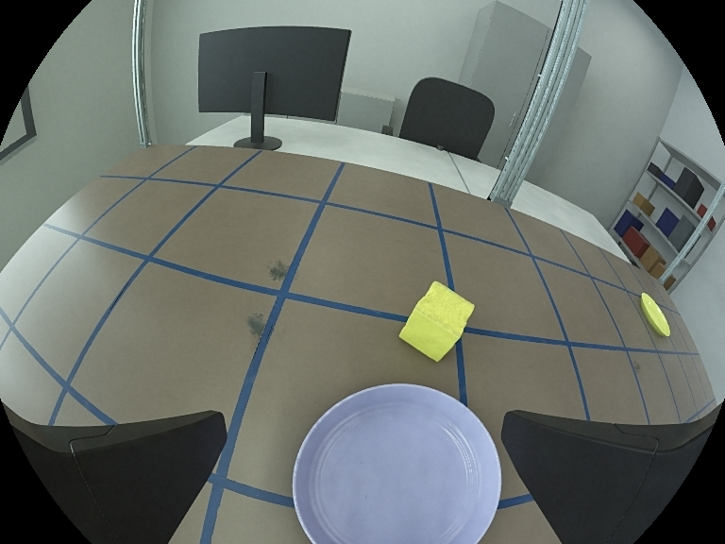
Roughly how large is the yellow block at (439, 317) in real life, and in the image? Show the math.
Physical span ≈ 8.2 cm
Edge pixels: (419, 350), (456, 293)
Apparent span = √((456 - 419)² + (350 - 293)²) = 68 px
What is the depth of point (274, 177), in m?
0.55
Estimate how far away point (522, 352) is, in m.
0.33
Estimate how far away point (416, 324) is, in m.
0.29
